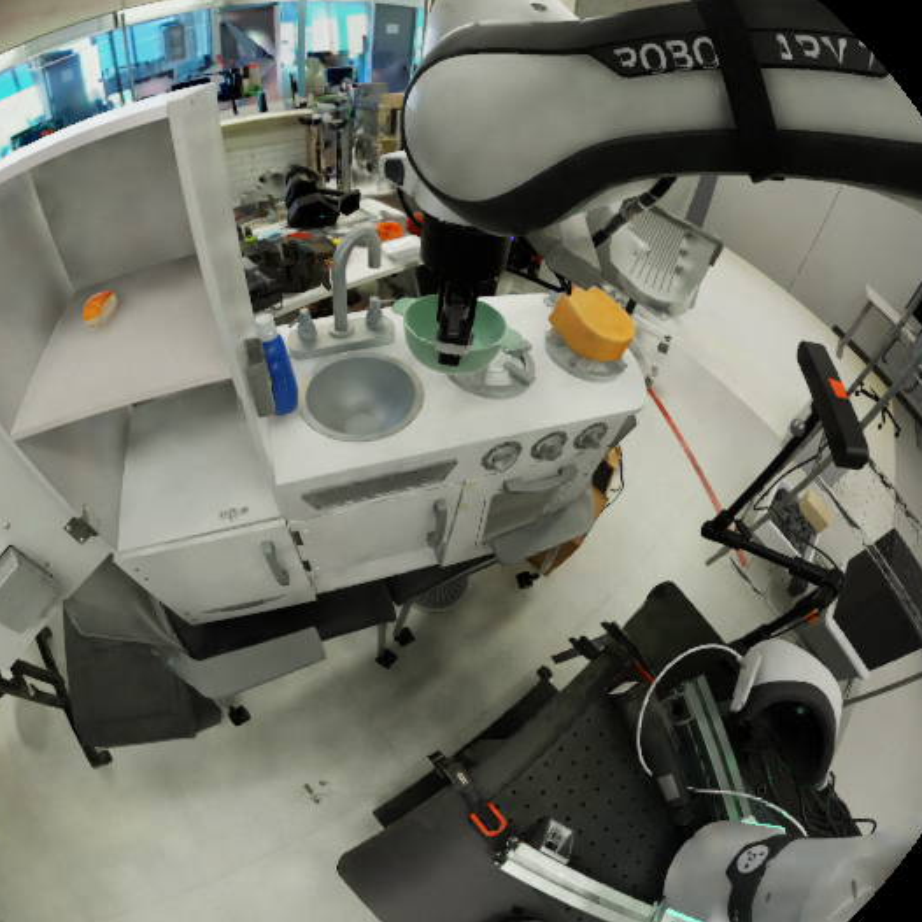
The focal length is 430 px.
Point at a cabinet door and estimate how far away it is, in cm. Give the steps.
Position in the image: (333, 546)
Opposite edges: (298, 549), (455, 512)
Apparent size = √((455 − 298)² + (549 − 512)²) = 161 px
True size ≈ 24.1 cm
Depth = focal length × true size ÷ apparent size = 430 × 24.1 ÷ 161 = 64.4 cm
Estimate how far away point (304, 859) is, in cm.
82.3
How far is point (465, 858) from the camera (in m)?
0.351
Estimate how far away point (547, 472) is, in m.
0.638
